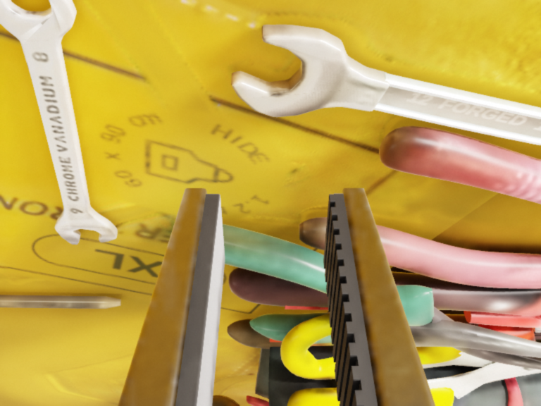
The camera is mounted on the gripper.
| deeper of the slim silver metal rod at pixel (34, 300) and the small silver open-end wrench at pixel (54, 91) | The slim silver metal rod. |
| Euclidean distance the slim silver metal rod at pixel (34, 300) to the point at (527, 278) | 22 cm. |
| the large silver open-end wrench at pixel (404, 98) distance from lens | 16 cm. |
| 3D distance between the small silver open-end wrench at pixel (54, 91) and the pink handled pliers at pixel (408, 156) | 11 cm. |
| the point at (439, 280) depth value | 25 cm. |
